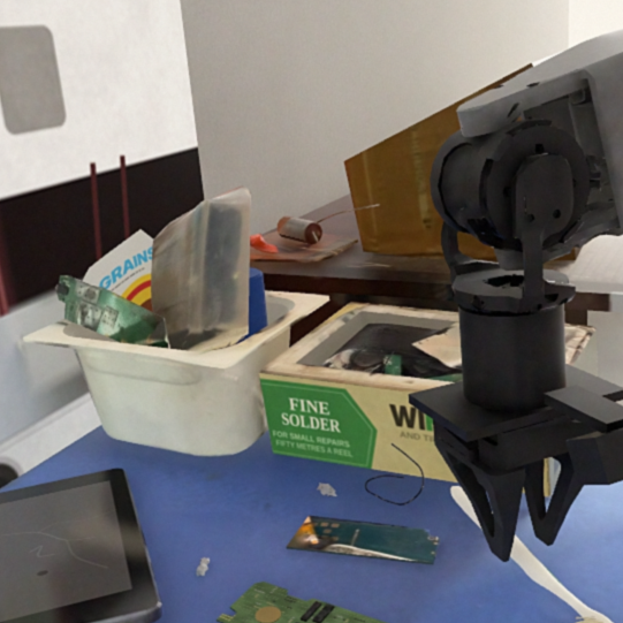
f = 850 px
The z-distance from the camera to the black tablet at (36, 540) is 56.0 centimeters.
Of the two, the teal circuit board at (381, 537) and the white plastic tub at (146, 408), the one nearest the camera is the teal circuit board.
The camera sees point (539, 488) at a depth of 52.1 centimeters.
